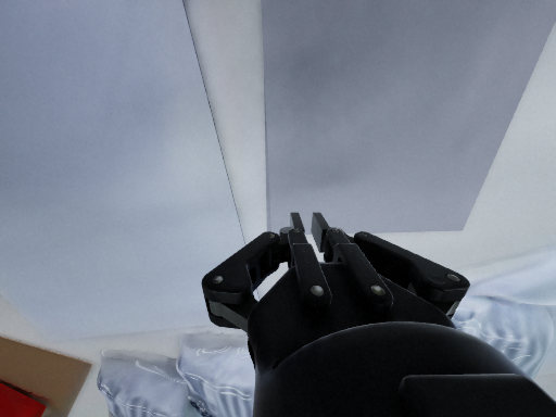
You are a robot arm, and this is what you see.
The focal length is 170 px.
**Question:** Relative to the camera, is the surface at x=154, y=277 nearer than the surface at x=230, y=312? Write 1 for yes and 0 for no.
**Answer:** 0

**Question:** Need depth of the surface at x=156, y=26 from the camera. Report lengths in centimetres. Digits only.
**Answer:** 18.8

**Question:** Find the depth of the surface at x=65, y=392. Report lengths in centimetres. Digits only.
**Answer:** 45.4

**Question:** Please tell me the depth of the surface at x=151, y=165 as seen from the camera. Report lengths in centimetres. Digits only.
**Answer:** 24.2

**Question:** Say whether the surface at x=220, y=256 is located less than 10 cm from the camera that shot this. Write 1 for yes and 0 for no.
**Answer:** 0

**Question:** What is the distance between the camera and the surface at x=26, y=303 (centimetres)? Digits only.
**Answer:** 33.2

